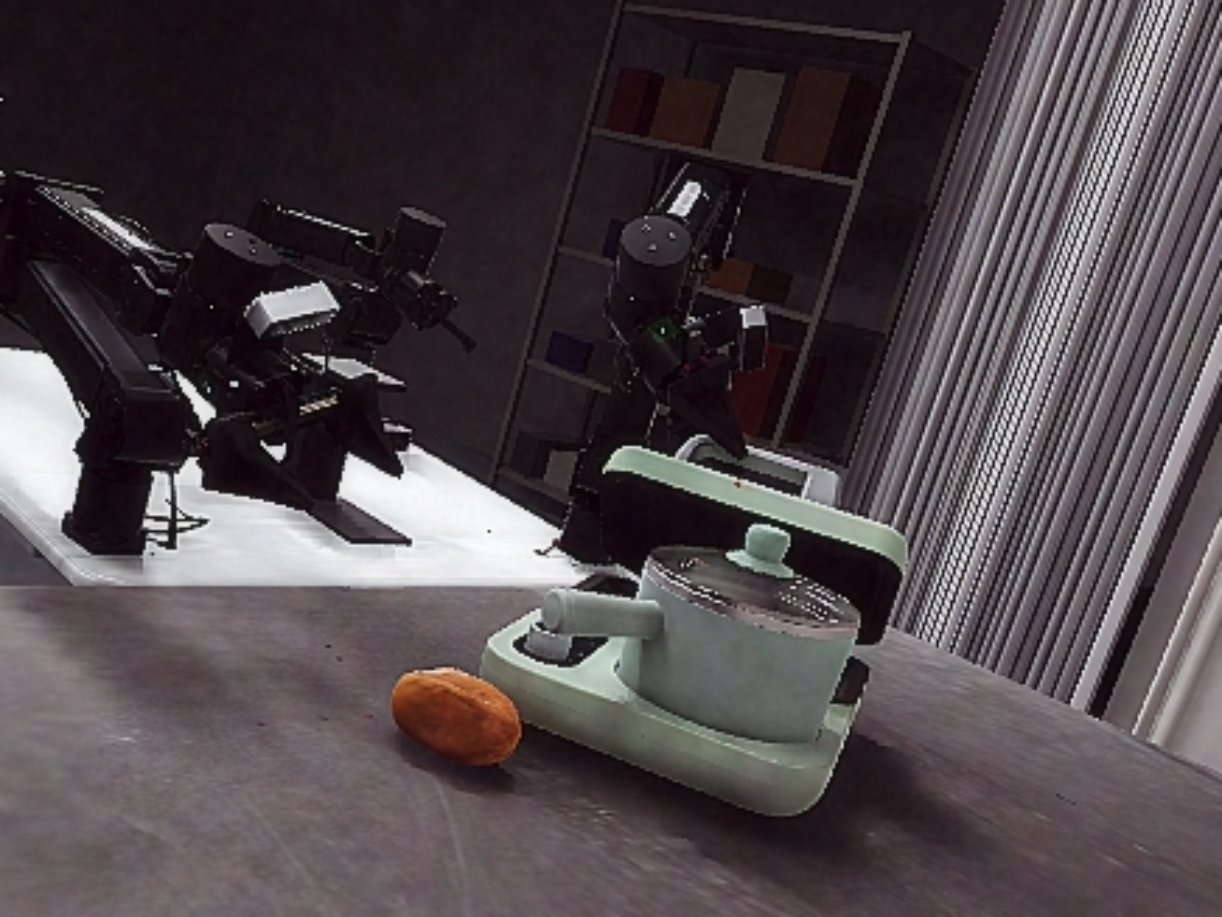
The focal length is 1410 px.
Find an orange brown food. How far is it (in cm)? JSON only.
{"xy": [444, 710], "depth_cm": 94.2}
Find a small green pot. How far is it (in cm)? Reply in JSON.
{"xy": [688, 629], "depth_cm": 97.3}
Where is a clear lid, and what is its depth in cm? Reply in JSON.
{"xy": [777, 595], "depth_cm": 97.0}
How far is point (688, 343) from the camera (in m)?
1.174
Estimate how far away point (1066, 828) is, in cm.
113.9
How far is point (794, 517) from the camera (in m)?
1.134
